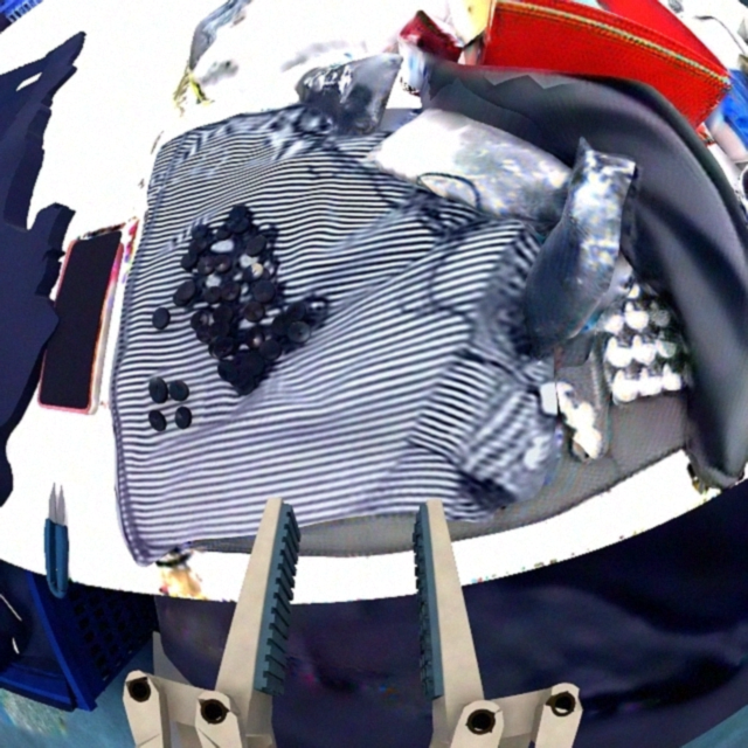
distance left right from fingers to the phone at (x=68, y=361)?

left: 23.8cm

how far is the surface at (x=195, y=476) off the gripper centerline, left or right?

left: 10.4cm

how far is the surface at (x=16, y=443) off the gripper centerline, left or right?

left: 32.2cm

Is the surface at (x=270, y=255) left or right of the robot hand?

left

What advance is still needed to bring the fingertips level with the surface at (x=270, y=255)?

17.7cm

How much approach distance remains between the fingertips and the phone?

13.2cm

